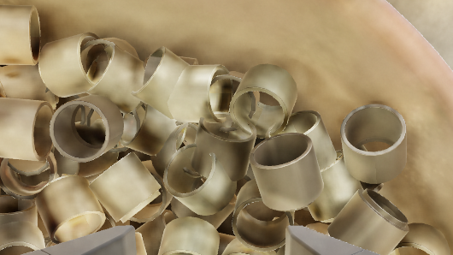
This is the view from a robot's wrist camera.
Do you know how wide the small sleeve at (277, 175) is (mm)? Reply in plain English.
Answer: Around 25mm across.
